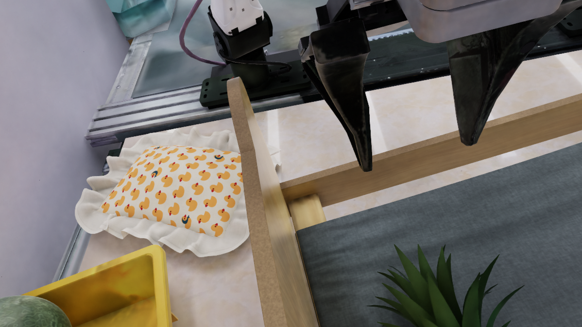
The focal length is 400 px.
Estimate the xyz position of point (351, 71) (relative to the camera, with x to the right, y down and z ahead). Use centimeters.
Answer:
(2.7, -4.0, 17.8)

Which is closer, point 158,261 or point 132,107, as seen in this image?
point 158,261

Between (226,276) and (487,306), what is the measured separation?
11.26 inches

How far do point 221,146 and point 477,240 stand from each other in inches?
15.23

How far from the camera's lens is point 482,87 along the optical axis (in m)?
0.218

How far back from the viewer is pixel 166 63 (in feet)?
2.815

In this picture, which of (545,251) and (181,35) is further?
(181,35)

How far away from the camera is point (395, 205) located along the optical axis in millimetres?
412

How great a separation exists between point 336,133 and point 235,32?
8.22 inches

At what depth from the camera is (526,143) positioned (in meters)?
0.457

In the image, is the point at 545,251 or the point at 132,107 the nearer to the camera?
the point at 545,251

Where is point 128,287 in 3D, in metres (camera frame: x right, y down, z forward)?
(-0.188, 0.144, 0.470)

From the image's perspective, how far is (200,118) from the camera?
2.357 feet

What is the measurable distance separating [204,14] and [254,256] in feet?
2.995

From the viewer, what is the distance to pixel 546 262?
346 millimetres

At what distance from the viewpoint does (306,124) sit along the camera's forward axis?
2.108ft

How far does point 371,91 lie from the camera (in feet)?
2.178
